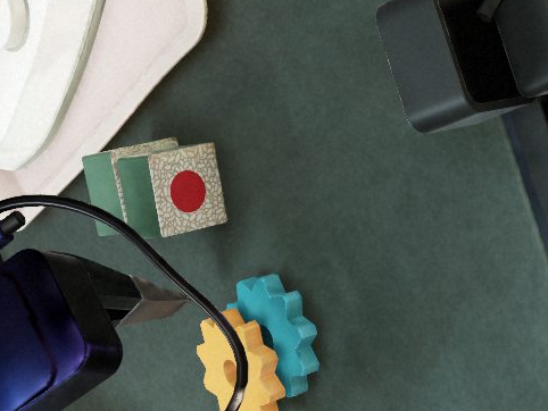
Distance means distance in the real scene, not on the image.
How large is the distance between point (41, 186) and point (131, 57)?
0.108 meters

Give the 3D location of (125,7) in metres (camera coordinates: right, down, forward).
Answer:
(-0.066, -0.088, 0.762)

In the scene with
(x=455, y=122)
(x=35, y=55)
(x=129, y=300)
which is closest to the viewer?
(x=455, y=122)

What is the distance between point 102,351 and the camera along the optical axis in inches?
22.32

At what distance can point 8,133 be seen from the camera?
0.813 meters

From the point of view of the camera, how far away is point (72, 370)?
0.558m

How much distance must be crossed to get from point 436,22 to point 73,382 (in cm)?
16.8

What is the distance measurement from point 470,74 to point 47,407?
0.180 m

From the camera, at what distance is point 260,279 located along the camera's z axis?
0.710m

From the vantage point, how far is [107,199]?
0.742 metres

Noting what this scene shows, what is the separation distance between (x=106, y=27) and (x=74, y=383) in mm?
252

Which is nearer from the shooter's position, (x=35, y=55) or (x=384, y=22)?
(x=384, y=22)

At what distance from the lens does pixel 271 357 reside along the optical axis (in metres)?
0.707

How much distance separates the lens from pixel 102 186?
74.3 centimetres

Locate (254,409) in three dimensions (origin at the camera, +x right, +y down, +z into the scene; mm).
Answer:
(-8, 86, 719)

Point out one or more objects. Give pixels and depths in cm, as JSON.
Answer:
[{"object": "teal gear", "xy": [279, 315], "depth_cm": 70.5}, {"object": "green block", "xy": [155, 192], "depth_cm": 71.6}]

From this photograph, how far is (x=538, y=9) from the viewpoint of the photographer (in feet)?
1.857

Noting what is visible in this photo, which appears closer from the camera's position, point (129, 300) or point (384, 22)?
point (384, 22)
